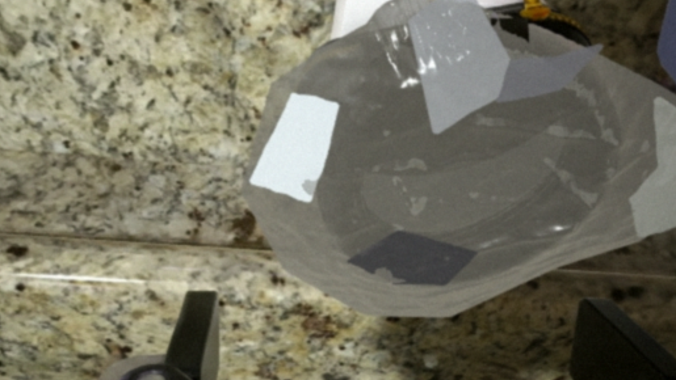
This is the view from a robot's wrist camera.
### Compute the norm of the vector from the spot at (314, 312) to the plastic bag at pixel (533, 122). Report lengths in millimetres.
Approximately 162 millimetres

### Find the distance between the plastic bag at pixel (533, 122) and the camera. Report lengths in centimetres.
Approximately 25.2 centimetres

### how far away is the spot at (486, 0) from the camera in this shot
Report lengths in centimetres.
Approximately 31.4 centimetres

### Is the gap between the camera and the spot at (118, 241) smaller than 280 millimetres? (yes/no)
No

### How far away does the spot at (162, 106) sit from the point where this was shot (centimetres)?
Approximately 39.3 centimetres

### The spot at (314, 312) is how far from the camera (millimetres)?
Approximately 351 millimetres

